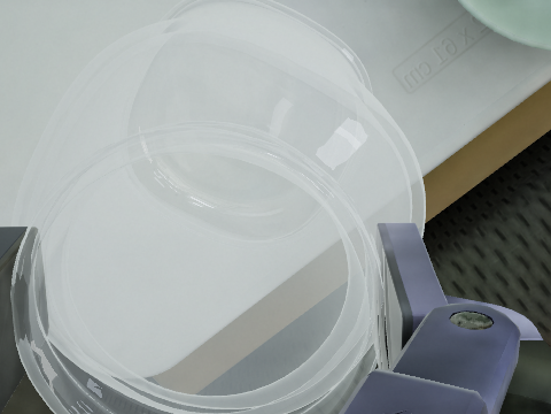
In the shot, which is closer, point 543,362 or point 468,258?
point 543,362

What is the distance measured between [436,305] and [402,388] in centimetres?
3.4

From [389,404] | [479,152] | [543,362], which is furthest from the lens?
[479,152]

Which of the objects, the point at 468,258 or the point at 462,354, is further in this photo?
the point at 468,258

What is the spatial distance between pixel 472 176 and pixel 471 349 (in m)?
0.432

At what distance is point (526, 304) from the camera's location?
1.802 feet

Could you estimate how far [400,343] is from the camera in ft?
0.354

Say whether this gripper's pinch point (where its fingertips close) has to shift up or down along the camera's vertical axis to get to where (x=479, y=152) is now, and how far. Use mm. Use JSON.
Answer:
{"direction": "up", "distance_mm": 46}

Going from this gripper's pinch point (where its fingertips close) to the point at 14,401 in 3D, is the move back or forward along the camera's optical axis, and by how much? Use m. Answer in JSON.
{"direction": "forward", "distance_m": 0.634}

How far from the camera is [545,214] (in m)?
0.535

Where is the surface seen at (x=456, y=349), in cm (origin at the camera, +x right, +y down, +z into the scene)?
(2.1, 1.6, 9.0)

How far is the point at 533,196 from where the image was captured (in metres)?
0.541

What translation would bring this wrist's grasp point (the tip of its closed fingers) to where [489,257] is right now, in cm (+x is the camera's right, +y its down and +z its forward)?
(15.8, 2.2, 39.5)

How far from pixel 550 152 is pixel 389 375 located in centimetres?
52.5

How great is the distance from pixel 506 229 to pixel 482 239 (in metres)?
0.018

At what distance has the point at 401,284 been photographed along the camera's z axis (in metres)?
0.114

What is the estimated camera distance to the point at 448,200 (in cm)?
51.4

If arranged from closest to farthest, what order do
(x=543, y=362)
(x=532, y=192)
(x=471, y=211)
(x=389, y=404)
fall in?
1. (x=389, y=404)
2. (x=543, y=362)
3. (x=532, y=192)
4. (x=471, y=211)

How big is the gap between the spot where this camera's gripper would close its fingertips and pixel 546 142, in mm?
485

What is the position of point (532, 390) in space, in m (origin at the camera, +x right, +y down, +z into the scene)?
(0.030, 0.022, 0.093)

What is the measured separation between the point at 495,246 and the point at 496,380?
1.561 feet

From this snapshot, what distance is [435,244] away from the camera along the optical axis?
1.882 feet

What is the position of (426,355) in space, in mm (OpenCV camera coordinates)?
(17, 17, 89)

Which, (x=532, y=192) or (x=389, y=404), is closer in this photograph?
(x=389, y=404)

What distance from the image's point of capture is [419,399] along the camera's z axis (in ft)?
0.240

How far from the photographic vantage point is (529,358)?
10.1 centimetres
